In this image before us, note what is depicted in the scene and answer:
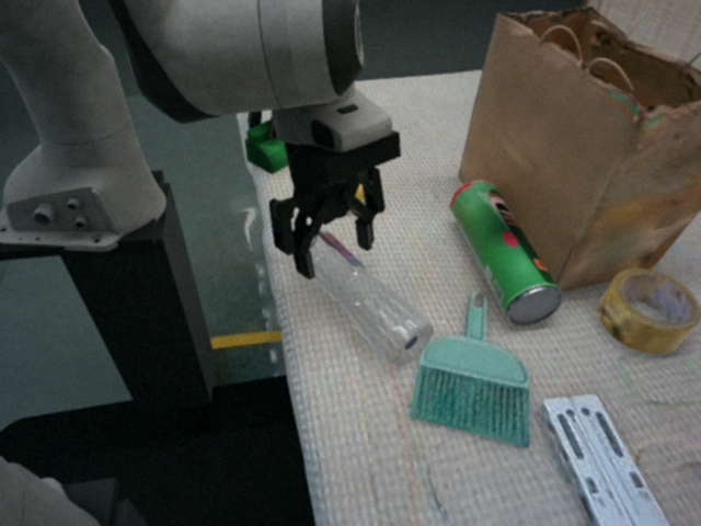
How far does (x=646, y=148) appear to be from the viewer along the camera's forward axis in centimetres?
51.1

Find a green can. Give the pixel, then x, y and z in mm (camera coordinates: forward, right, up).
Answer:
(523, 276), at (581, 203, -16)

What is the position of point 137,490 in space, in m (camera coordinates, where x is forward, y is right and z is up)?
(1.001, -0.432, -0.461)

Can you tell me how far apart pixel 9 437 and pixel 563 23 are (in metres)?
1.318

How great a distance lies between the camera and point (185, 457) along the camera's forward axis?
105.4 centimetres

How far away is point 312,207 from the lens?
54.0 centimetres

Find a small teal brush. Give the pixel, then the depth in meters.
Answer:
[449,353], 0.564 meters

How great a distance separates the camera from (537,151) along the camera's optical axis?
2.083 feet

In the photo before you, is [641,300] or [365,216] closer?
[365,216]

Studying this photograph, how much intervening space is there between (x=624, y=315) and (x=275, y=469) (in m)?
0.766

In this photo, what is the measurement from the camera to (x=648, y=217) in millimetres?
582

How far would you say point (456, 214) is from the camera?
0.710 meters

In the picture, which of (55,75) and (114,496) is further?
(55,75)

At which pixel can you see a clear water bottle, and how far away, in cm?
(409, 331), 52.1 cm

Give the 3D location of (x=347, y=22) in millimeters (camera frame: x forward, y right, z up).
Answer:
(361, -2, 176)

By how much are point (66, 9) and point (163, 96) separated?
21.8cm

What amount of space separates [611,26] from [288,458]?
97.1 cm

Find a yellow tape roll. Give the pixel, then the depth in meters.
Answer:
(658, 296), 0.629 meters

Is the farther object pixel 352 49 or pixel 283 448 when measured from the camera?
pixel 283 448

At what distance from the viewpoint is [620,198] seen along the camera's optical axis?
0.549 meters

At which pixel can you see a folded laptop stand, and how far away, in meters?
(605, 489), 0.455 meters

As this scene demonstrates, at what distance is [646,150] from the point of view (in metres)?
0.513
